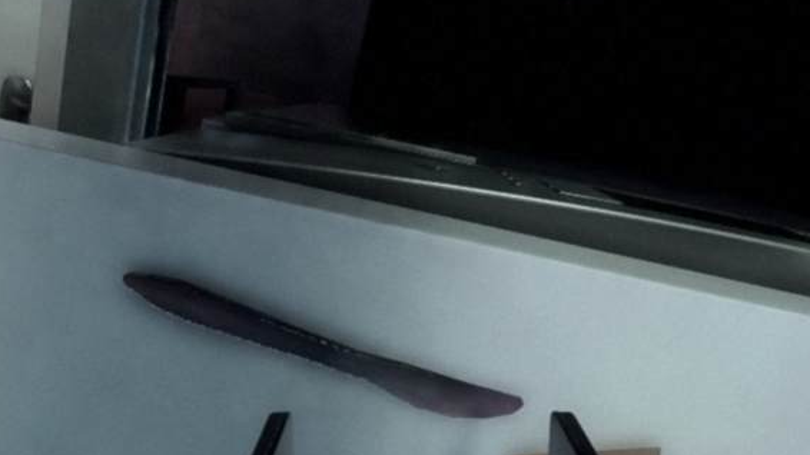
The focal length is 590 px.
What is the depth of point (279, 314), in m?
0.226
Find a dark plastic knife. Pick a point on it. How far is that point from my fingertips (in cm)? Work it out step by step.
Where the fingertips would meet: at (419, 423), depth ≈ 18.4 cm
Dark plastic knife: at (441, 387), depth ≈ 23.0 cm
Ahead = object depth − fingertip depth = 23.0 − 18.4 = 4.6 cm
Right of the fingertips ≈ 1.0 cm
Down from the fingertips ≈ 0.2 cm
Total distance = √(ahead² + right² + down²) = √(4.6² + 1.0² + 0.2²) = 4.7 cm
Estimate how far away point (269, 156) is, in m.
0.273
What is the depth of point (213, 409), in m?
0.234
